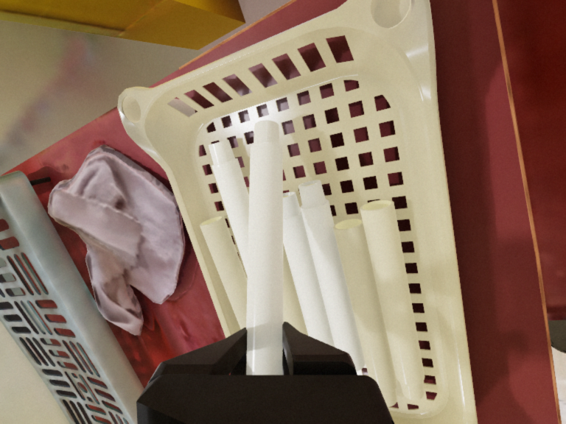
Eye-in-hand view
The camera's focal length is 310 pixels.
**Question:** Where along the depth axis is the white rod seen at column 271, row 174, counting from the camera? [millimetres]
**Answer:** approx. 174 mm

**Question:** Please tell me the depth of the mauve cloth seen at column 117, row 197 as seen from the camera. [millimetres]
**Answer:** approx. 298 mm

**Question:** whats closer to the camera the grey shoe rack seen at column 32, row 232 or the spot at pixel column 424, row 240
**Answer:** the spot at pixel column 424, row 240

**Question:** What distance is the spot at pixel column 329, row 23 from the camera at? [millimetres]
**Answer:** approx. 142 mm

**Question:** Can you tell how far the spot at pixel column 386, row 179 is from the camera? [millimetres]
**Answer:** approx. 191 mm

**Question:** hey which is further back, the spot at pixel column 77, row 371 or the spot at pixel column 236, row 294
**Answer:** the spot at pixel column 77, row 371

